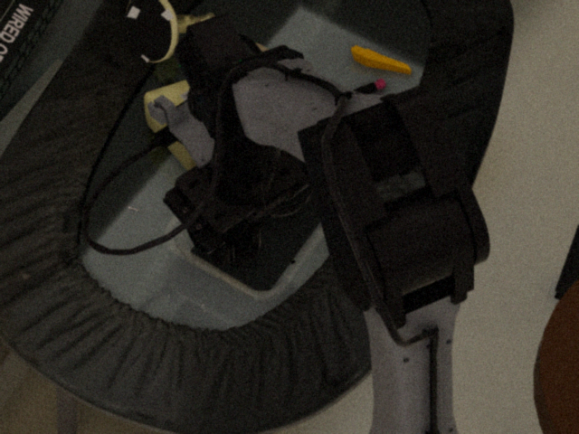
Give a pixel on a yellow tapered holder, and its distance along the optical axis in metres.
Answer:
(369, 58), 1.542 metres

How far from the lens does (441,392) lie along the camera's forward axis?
1043 mm

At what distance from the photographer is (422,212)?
3.104ft

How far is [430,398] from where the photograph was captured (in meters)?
1.032

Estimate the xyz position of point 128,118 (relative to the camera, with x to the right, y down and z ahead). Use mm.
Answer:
(-167, -102, 1505)

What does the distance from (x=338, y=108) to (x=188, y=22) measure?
0.612m

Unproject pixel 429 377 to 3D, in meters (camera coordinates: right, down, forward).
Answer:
(0.099, 0.113, 1.023)

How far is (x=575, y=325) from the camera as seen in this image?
4.911ft

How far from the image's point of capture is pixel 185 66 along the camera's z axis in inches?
48.93

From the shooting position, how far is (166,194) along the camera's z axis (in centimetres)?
130.9

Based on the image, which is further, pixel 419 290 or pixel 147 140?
pixel 147 140

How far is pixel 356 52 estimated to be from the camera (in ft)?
5.062

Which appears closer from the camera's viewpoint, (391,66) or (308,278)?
(308,278)

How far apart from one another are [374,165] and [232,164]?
11.07 inches

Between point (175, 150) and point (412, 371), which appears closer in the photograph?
point (412, 371)

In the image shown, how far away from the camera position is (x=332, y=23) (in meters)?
1.587

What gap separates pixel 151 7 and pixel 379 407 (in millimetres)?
602

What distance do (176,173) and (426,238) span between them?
0.570 meters
